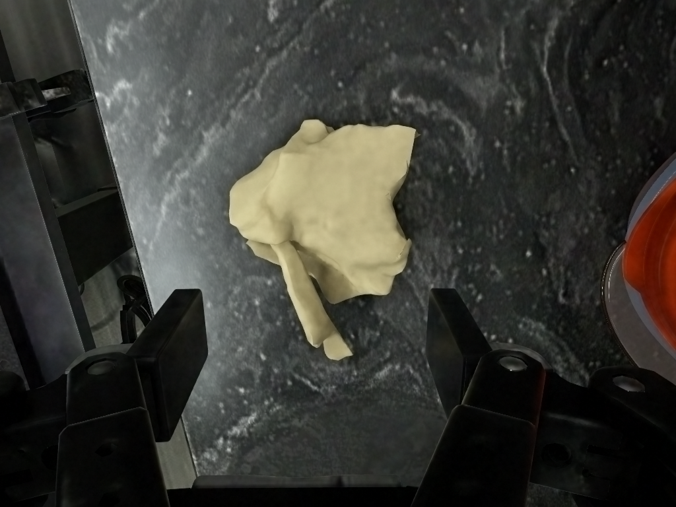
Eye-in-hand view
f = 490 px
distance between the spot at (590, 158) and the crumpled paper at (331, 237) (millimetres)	113
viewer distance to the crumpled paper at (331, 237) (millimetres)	171
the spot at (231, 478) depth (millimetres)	69
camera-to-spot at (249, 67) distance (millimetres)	189
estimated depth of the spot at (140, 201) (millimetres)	206
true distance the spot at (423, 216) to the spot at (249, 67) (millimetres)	92
